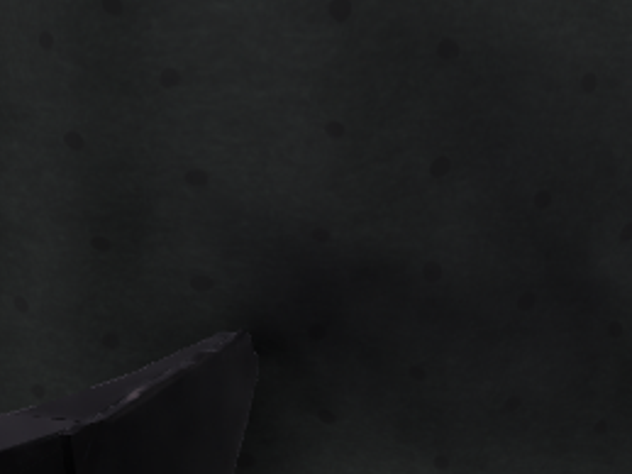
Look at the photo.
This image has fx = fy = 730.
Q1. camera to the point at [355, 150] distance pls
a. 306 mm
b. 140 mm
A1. b

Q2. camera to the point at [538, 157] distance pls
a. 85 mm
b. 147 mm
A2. b

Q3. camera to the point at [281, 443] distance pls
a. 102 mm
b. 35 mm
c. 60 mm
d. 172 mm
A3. d

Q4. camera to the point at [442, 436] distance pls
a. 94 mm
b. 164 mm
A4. b

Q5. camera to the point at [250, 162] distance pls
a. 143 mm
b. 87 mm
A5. a

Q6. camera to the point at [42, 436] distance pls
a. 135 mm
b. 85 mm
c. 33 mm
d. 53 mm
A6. b

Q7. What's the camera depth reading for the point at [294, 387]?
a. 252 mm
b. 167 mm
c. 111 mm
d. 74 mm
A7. b

